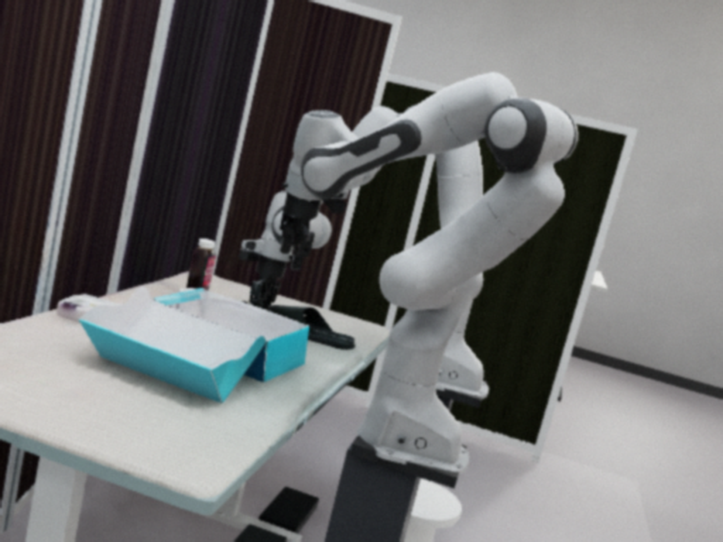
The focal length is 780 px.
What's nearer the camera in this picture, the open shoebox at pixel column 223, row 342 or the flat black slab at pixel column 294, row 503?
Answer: The open shoebox is in front.
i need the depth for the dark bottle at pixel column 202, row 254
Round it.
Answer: It's 7 ft away.
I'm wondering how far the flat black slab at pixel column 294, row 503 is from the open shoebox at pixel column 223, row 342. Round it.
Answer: I'd say 4 ft.
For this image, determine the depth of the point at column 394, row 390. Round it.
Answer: About 5 ft from the camera.
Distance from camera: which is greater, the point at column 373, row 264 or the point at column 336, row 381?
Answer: I think the point at column 373, row 264.
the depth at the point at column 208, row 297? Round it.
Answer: 7 ft.
